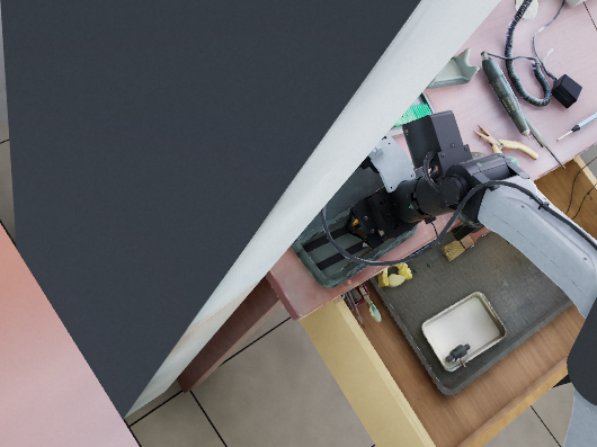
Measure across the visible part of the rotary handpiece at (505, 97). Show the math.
True span ≈ 18.7 cm
Edges: (482, 52), (529, 141)
Apparent span = √((529 − 482)² + (141 − 52)²) = 101 px
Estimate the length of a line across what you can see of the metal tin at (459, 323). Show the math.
True span ≈ 9.5 cm
Edges: (449, 306), (478, 354)
Apparent span = √((478 − 449)² + (354 − 306)²) = 56 px
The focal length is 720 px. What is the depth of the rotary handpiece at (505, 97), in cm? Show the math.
Distance from the camera = focal length × true span / apparent span = 720 × 18.7 / 101 = 133.3 cm
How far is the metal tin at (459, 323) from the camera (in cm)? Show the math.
Distance from the camera = focal length × true span / apparent span = 720 × 9.5 / 56 = 122.1 cm
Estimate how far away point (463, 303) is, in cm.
128.7
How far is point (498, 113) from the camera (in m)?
1.290
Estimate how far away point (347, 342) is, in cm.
107.6
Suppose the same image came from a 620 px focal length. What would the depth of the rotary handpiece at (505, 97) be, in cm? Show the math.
Distance from the camera = focal length × true span / apparent span = 620 × 18.7 / 101 = 114.8 cm
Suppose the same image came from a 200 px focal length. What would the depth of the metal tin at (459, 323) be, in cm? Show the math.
Distance from the camera = focal length × true span / apparent span = 200 × 9.5 / 56 = 33.9 cm
